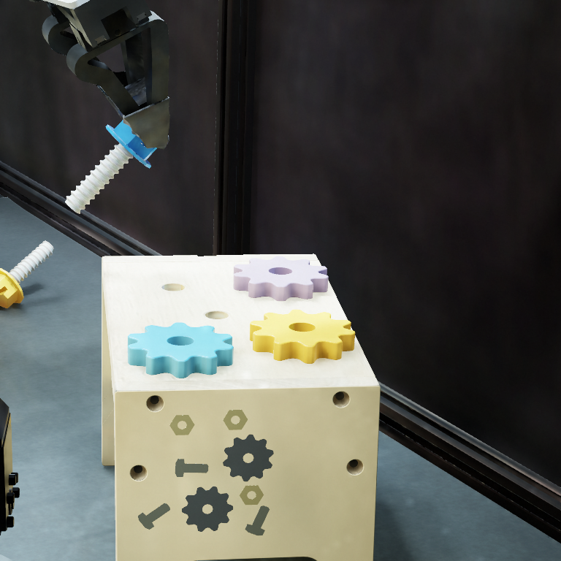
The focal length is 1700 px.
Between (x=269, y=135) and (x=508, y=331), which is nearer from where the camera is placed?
(x=508, y=331)

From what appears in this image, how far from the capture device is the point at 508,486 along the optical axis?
978 millimetres

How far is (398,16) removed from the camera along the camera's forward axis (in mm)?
1044

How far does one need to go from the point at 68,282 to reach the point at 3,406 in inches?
28.81

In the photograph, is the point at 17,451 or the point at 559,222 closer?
the point at 559,222

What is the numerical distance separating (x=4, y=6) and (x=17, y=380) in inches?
20.82

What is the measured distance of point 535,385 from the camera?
982 mm

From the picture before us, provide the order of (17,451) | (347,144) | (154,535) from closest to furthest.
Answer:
(154,535) < (17,451) < (347,144)

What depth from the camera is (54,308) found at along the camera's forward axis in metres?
1.281

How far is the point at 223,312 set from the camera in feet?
2.980

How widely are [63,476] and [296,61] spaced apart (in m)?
0.331

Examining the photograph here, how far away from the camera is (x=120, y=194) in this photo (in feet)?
4.631

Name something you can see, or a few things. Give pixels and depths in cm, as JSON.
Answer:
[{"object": "blue gear", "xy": [160, 354], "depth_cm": 82.1}, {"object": "yellow headed bolt", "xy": [9, 279], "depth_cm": 126.7}, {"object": "blue headed bolt", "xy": [126, 152], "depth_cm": 96.3}, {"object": "purple gear", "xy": [291, 275], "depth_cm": 94.3}]

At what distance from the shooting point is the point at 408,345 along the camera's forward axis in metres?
1.085

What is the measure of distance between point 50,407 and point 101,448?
2.87 inches

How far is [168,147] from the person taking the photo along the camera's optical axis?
132.6cm

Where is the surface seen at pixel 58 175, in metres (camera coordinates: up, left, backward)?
(0.093, 0.198, -1.518)

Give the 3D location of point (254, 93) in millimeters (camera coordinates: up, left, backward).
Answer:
(132, 18, -1203)
